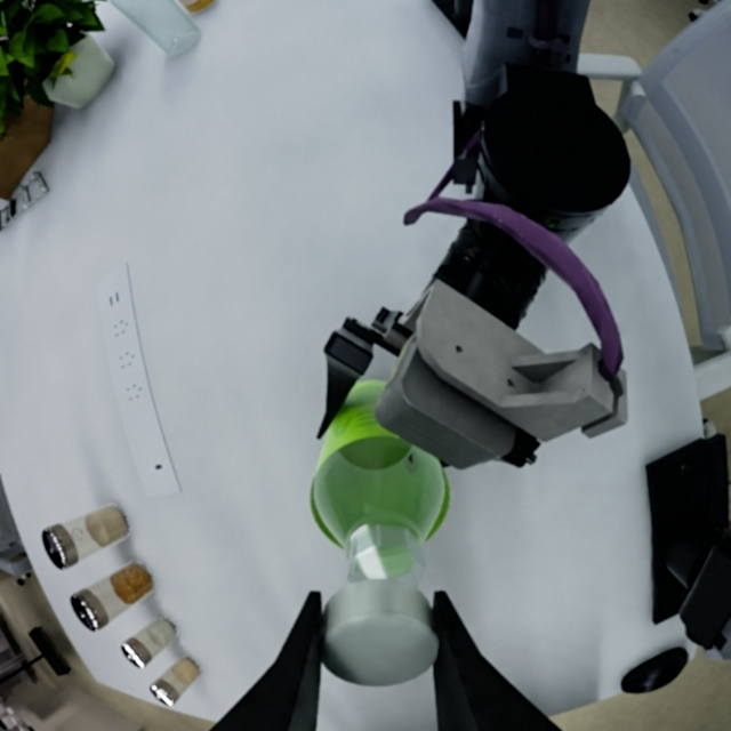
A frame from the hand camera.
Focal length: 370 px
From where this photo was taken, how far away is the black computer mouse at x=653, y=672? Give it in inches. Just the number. 9.5
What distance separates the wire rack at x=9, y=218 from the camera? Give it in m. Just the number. 0.491
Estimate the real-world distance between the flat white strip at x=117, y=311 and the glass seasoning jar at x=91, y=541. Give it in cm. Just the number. 29.8
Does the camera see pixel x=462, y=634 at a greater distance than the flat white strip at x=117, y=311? no
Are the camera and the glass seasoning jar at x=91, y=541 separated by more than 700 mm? no
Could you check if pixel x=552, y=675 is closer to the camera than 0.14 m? no
